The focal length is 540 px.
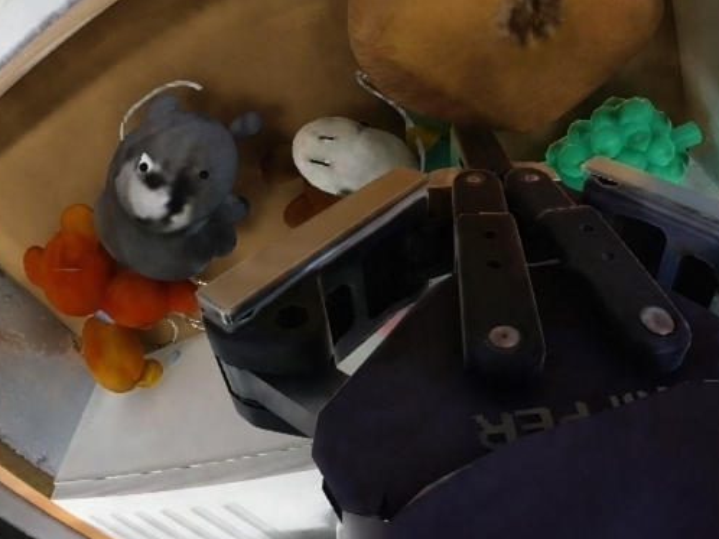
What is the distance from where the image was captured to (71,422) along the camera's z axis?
0.834 feet

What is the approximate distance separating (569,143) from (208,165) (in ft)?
0.408

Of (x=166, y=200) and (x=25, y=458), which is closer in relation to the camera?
(x=166, y=200)

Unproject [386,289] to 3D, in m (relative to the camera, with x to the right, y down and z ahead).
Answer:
(0.006, 0.005, 0.128)

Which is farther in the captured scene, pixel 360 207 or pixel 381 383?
pixel 360 207

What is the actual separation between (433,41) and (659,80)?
4.57 inches

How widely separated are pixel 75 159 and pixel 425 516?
0.208 m

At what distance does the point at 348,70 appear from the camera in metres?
0.177

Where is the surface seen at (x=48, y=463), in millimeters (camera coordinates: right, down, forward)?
(-159, 99, 230)

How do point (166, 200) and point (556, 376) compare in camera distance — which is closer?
point (556, 376)

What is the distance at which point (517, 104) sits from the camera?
0.128 metres

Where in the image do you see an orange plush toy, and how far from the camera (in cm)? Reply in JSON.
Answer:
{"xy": [104, 354], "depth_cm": 23.1}

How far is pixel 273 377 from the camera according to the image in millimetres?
91

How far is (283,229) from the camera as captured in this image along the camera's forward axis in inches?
8.96

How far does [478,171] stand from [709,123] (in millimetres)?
110

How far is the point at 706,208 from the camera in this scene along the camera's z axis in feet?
0.319

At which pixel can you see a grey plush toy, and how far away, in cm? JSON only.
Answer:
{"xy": [168, 179], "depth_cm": 15.1}

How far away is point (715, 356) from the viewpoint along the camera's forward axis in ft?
0.242

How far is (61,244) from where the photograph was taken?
192mm
